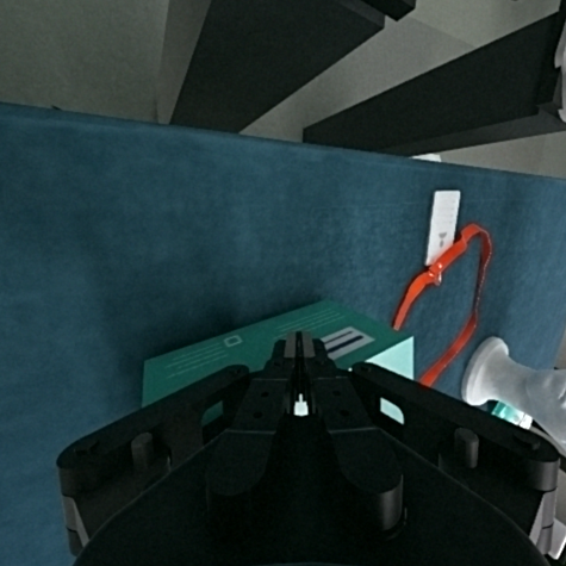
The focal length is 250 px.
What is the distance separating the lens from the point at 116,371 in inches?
7.34

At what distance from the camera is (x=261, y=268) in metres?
0.217

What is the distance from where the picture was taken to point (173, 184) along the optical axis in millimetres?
169

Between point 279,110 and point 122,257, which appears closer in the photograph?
point 122,257

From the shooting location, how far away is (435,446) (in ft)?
0.252

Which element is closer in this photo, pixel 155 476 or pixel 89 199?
pixel 155 476

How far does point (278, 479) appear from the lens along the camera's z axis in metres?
0.059

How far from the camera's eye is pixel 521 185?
15.77 inches

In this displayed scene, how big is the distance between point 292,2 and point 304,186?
0.143 meters

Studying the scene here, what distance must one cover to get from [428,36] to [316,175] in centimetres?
152.7

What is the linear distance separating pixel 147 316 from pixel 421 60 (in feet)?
5.285

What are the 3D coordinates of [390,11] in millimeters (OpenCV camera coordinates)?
(94, -239, 202)

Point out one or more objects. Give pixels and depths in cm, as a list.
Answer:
- id card [442, 205]: 30.5 cm
- orange lanyard [441, 265]: 31.8 cm

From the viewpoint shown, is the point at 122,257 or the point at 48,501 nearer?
the point at 122,257

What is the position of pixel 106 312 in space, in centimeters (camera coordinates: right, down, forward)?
(-11.6, 1.8, 17.3)

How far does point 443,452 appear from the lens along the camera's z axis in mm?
71

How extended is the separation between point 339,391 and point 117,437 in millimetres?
63

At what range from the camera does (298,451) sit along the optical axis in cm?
6.6
